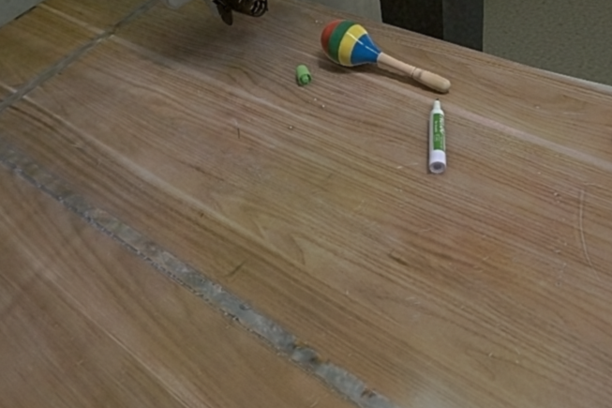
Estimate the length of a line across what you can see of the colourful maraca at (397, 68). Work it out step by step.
Actual size ≈ 18.2 cm
Opposite edges: (322, 31), (443, 91)
Size in pixels = sqrt((443 - 322)^2 + (91 - 31)^2) = 135 px
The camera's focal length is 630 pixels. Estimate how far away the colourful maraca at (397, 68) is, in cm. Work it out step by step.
Distance = focal length * actual size / size in pixels = 630 * 18.2 / 135 = 84.9 cm
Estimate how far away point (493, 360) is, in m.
0.546
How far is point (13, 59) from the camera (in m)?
1.051
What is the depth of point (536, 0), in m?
2.347
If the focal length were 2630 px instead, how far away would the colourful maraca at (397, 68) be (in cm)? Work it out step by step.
Distance = focal length * actual size / size in pixels = 2630 * 18.2 / 135 = 354.6 cm
